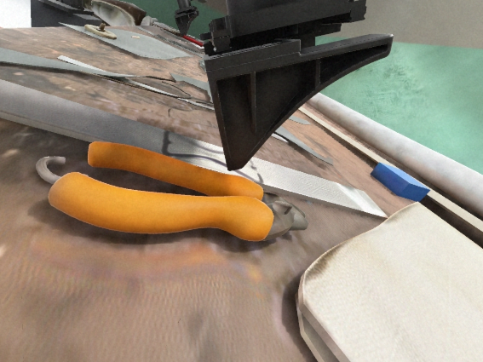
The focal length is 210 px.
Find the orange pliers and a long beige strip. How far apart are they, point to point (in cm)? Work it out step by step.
Orange pliers: at (136, 211), depth ≈ 10.0 cm
Long beige strip: at (471, 219), depth ≈ 32.3 cm
Difference in the image plane ≈ 42.2 cm
Depth difference = 32.3 - 10.0 = 22.3 cm
Straight-line distance = sqrt(difference in the image plane^2 + depth difference^2) = sqrt(42.2^2 + 22.3^2) = 47.7 cm
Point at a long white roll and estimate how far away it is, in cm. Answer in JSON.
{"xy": [412, 152], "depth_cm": 53.9}
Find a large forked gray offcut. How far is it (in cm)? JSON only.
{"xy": [300, 144], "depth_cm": 34.6}
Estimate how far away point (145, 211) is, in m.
0.101
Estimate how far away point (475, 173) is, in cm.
46.1
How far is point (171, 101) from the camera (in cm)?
30.4
